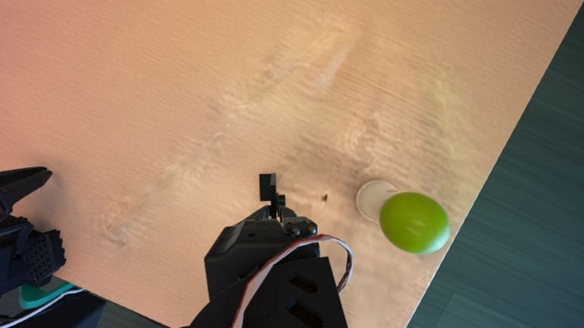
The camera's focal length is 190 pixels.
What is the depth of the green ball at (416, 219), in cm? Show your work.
Real span ≈ 5.9 cm
Edges: (392, 244), (435, 201)
Span in pixels = √((435 - 392)² + (244 - 201)²) = 61 px
Depth = focal length × real span / span in pixels = 190 × 5.9 / 61 = 18.4 cm
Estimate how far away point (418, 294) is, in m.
0.291
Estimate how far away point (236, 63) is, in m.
0.273
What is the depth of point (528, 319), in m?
1.049
